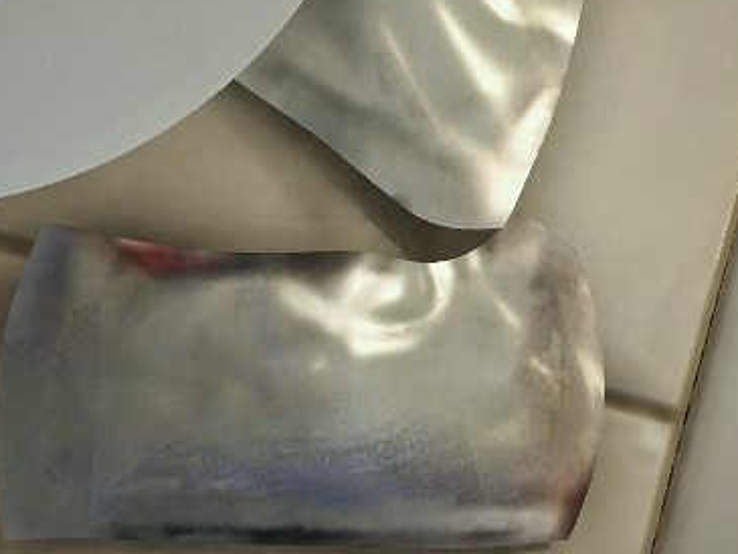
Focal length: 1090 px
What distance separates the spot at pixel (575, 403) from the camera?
122 mm
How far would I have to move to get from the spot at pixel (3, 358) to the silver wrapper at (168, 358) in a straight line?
18 mm
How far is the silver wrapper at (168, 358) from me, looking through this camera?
119 mm
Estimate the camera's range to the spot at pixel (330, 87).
120 mm
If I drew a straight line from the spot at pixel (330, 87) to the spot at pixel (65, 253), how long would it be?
34 mm
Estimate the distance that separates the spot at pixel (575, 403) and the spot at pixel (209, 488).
42 mm
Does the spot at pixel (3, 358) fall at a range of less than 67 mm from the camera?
no
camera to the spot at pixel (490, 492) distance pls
120 mm
